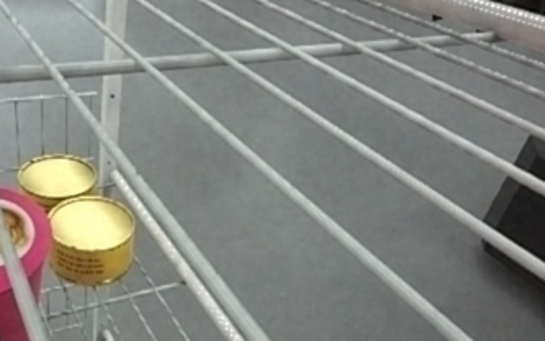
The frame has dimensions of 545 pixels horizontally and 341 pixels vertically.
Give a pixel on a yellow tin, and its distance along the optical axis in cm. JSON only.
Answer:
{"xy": [89, 230], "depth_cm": 41.6}

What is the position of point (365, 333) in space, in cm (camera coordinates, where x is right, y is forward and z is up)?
(14.2, 92.2, -26.7)

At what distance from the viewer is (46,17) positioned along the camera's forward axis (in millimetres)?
2095

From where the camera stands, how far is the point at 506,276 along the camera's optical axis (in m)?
1.159

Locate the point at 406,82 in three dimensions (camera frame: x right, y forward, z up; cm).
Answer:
(44.4, 209.3, 30.8)

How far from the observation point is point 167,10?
2.466 m

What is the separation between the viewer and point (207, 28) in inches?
90.76

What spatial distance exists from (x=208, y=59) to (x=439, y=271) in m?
1.051

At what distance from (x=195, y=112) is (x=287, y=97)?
2.4cm

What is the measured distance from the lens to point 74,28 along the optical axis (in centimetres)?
202.3

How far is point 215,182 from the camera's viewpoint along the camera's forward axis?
1228 millimetres

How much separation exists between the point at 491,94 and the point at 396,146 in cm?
70.3

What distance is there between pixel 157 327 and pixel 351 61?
161.6cm

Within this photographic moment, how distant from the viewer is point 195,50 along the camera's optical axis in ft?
6.672

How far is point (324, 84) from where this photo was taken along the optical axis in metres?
1.936
